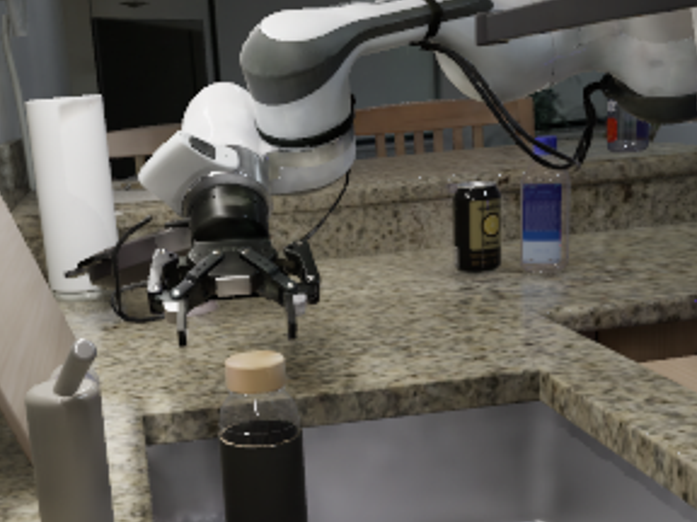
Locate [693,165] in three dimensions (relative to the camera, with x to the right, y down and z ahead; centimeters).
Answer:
(56.1, -15.0, 170.6)

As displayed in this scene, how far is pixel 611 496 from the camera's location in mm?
849

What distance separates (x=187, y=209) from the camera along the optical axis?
914 millimetres

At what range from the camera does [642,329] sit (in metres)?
1.233

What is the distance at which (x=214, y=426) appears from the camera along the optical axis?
34.19 inches

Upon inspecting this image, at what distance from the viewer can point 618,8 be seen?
715 millimetres

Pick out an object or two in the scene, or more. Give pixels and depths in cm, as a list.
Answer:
- cutting board (3, 349): 72.2 cm
- clear water bottle (548, 257): 136.4 cm
- black can (468, 204): 136.5 cm

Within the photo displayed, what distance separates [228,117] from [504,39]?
272mm

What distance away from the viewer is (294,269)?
0.878 metres

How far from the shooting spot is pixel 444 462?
94.6cm

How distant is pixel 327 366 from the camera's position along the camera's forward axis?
0.974 metres

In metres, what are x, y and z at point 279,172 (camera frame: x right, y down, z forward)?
(-0.072, -0.087, 0.984)
